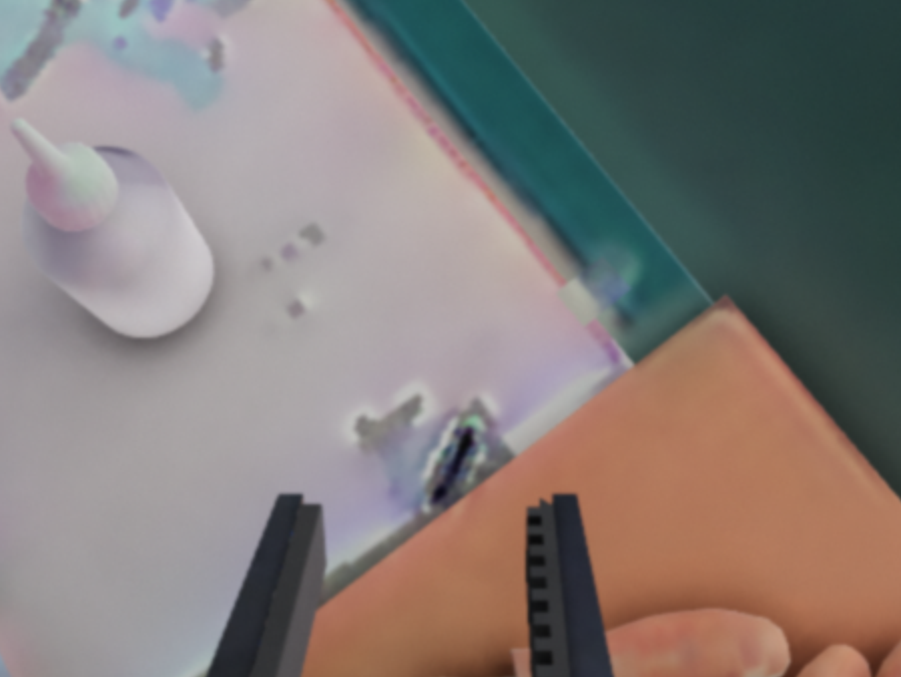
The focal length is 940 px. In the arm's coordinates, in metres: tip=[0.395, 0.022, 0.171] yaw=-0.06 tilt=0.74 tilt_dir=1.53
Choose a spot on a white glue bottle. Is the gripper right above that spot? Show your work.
White glue bottle: at (121, 278)
Going straight down, the gripper lands at: (458, 552)
Gap right in the picture ≈ -0.072 m
Gap up in the picture ≈ 0.055 m
Picture right, in the arm's axes = (cos(yaw), sin(yaw)) = (cos(-0.06), sin(-0.06)) = (0.998, -0.060)
Picture up, in the arm's axes = (-sin(yaw), cos(yaw)) = (0.060, 0.998)
Move = gap right × picture right + gap up × picture up = -0.072 × (0.998, -0.060) + 0.055 × (0.060, 0.998) = (-0.069, 0.059) m
New position = tip + move = (0.395, 0.022) + (-0.069, 0.059) = (0.326, 0.081) m
Distance to move = √((-0.069)² + 0.059²) = 0.091 m
Lined up (within 0.02 m)? 0.091 ≥ 0.02, so no
